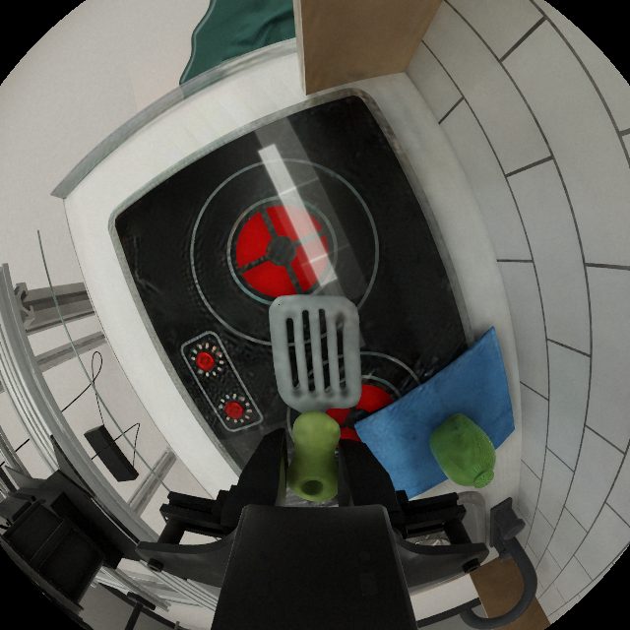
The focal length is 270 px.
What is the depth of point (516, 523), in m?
0.158
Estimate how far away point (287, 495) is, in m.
0.175
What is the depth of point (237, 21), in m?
0.418
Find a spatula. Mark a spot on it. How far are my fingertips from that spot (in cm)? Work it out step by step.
Where the fingertips would meet: at (314, 450), depth ≈ 10.8 cm
Spatula: at (308, 467), depth ≈ 9.6 cm
Forward = object depth - fingertip depth = 9.6 - 10.8 = -1.2 cm
Right of the fingertips ≈ -0.2 cm
Down from the fingertips ≈ 0.1 cm
Straight-line distance = √(forward² + right² + down²) = √((-1.2)² + (-0.2)² + 0.1²) = 1.2 cm
